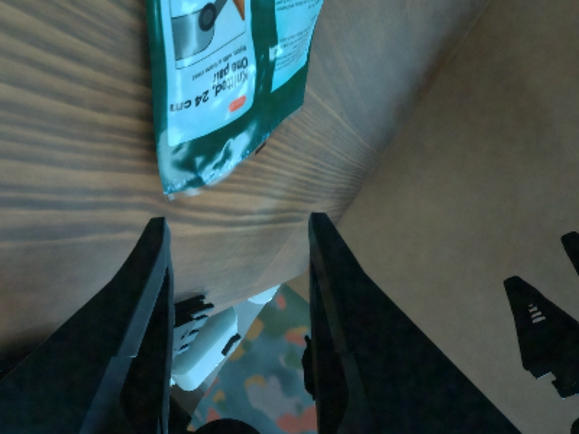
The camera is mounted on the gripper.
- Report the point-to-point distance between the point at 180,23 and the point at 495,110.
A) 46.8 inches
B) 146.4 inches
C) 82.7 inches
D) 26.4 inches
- D) 26.4 inches
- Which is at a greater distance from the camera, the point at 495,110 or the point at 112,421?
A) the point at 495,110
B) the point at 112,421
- A) the point at 495,110
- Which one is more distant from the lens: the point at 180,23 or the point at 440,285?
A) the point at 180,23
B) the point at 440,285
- B) the point at 440,285
